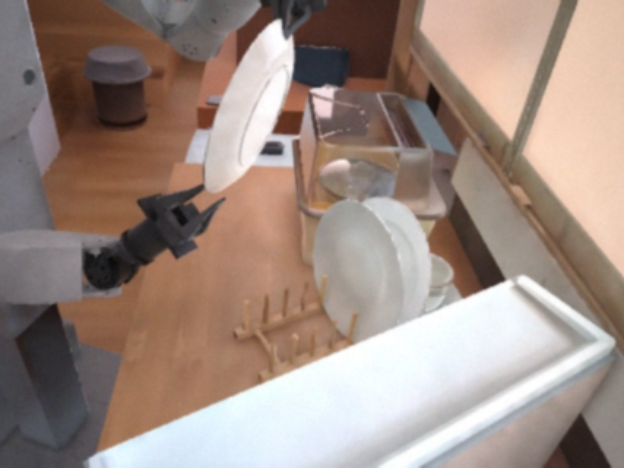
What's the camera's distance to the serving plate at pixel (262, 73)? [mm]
627 mm.
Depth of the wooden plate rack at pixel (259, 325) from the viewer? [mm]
934 mm.
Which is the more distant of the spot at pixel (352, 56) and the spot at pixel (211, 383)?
The spot at pixel (352, 56).
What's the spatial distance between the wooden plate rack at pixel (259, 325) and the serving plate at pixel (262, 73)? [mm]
475 mm.
